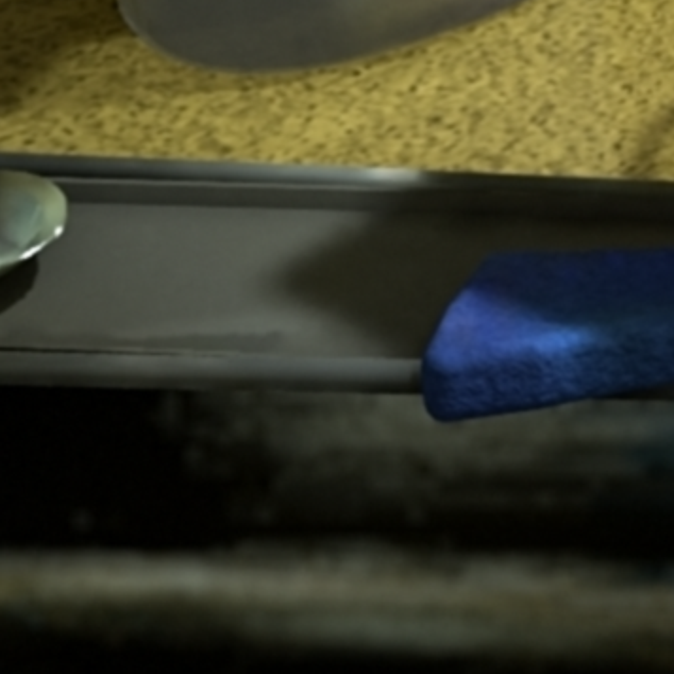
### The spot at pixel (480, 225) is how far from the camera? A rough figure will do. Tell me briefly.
112cm.

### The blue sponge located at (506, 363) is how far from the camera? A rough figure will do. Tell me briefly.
102cm.

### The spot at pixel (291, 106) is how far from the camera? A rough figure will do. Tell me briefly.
119cm.

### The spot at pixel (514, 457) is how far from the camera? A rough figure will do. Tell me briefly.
119cm.

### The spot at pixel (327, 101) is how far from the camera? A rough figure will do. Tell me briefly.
119cm.

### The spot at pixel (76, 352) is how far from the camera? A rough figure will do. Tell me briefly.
109cm.

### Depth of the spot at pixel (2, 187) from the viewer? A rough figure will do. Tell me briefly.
Roughly 114cm from the viewpoint.

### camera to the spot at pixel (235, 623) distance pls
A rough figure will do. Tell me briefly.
About 123cm from the camera.

